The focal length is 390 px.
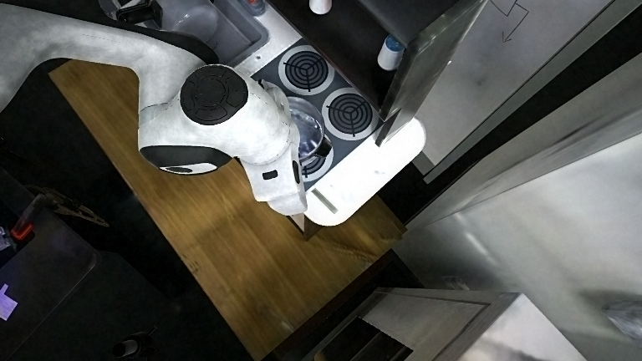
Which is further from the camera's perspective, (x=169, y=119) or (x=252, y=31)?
(x=252, y=31)

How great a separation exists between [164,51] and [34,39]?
132 millimetres

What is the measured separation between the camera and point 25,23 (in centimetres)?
36.9

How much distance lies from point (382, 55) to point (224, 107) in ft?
0.90

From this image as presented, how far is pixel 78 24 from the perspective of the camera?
411 mm

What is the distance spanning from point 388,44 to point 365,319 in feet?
2.85

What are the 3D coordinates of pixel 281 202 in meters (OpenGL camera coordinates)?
(-0.057, -0.032, -0.566)

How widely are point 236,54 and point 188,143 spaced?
51.7 cm

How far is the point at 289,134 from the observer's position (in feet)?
1.72

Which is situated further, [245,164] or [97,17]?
[245,164]

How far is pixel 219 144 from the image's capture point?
449 millimetres

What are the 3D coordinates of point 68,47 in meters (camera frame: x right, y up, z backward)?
(-0.269, 0.142, -0.419)

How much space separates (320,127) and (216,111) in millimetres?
343

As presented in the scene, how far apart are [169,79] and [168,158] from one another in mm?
94

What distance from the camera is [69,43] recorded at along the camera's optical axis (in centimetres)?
41.5

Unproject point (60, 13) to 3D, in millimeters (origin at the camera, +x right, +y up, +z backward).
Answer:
(-265, 169, -401)

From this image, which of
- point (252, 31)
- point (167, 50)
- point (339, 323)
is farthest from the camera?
point (339, 323)

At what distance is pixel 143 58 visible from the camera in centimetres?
47.6

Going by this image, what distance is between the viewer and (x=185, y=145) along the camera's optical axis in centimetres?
45.4

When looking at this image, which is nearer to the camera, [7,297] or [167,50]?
[167,50]

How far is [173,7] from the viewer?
797mm

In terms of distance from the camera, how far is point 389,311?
102.1 cm

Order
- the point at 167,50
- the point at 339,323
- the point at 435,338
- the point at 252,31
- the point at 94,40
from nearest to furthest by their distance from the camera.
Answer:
the point at 94,40 < the point at 167,50 < the point at 435,338 < the point at 252,31 < the point at 339,323
